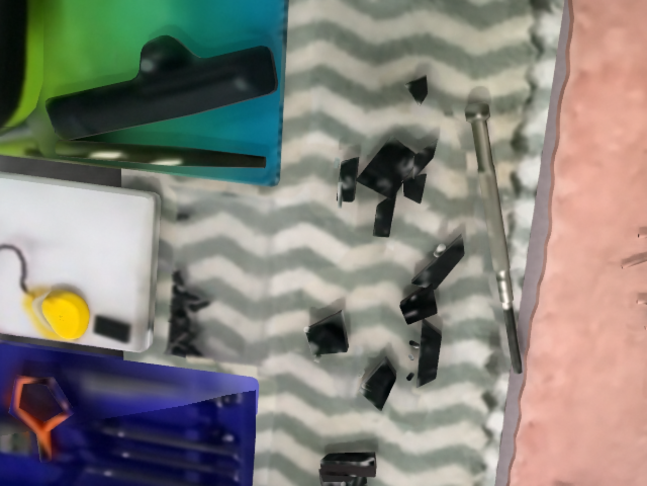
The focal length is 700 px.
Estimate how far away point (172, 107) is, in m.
0.255
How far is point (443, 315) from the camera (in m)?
0.259
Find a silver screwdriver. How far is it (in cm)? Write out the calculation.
Pixel: (482, 139)
Endpoints: (475, 103), (520, 373)
Span in the image = sqrt((520 - 475)^2 + (373 - 103)^2) = 274 px
True span ≈ 9.8 cm
Distance = focal length * true span / span in the image = 700 * 9.8 / 274 = 25.0 cm
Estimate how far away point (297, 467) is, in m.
0.279
